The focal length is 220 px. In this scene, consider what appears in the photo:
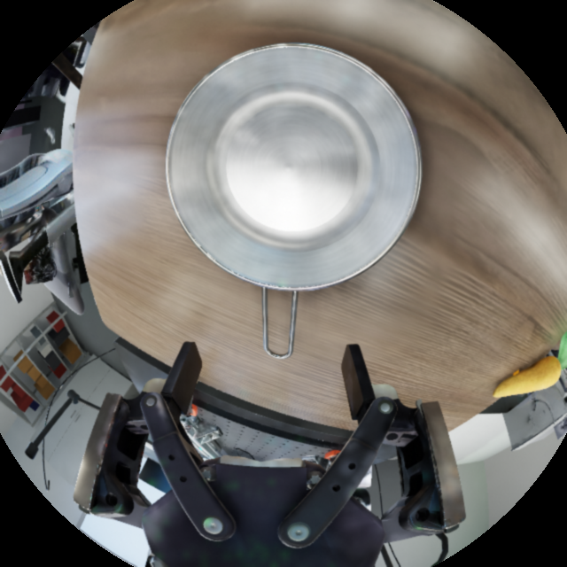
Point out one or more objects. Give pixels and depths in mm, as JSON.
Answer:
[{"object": "silver pan", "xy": [312, 150], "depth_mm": 107}, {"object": "plush toy", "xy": [505, 386], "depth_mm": 151}]

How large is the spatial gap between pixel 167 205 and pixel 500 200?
23.7cm

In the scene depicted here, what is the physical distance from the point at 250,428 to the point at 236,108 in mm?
389

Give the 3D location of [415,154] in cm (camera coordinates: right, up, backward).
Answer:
(6.0, 5.9, -7.6)

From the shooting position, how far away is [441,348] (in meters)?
0.159

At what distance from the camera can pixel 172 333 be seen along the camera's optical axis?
230 mm

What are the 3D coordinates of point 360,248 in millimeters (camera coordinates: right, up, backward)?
(42, 19, -116)

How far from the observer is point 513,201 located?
8.3 centimetres

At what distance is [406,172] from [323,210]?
53 millimetres

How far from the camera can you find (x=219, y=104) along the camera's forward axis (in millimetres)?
91

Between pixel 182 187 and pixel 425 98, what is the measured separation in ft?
0.502

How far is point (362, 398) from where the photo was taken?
82 mm

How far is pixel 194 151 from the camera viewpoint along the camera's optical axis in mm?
108

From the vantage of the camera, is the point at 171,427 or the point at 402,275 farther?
the point at 402,275

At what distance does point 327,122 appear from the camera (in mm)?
96

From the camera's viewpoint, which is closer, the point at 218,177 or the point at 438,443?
the point at 438,443

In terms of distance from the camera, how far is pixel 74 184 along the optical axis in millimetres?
150

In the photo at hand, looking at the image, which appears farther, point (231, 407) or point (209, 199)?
point (231, 407)
